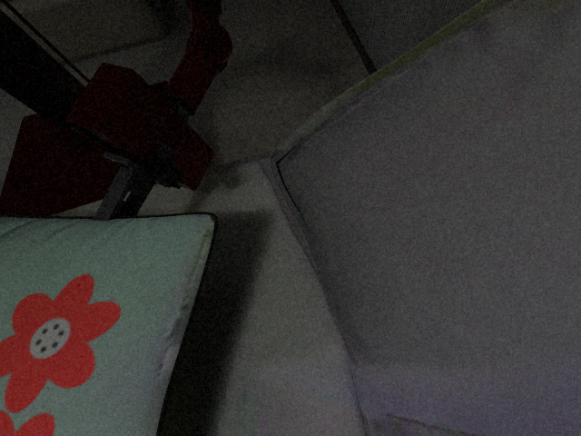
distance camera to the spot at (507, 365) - 5.6 inches
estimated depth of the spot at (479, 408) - 5.9 inches
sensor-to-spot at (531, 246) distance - 5.7 inches
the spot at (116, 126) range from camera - 10.5 inches
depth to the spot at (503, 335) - 5.8 inches
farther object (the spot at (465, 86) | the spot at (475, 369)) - the spot at (465, 86)
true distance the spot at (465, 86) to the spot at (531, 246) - 5.8 inches
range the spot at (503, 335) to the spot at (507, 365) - 0.7 inches
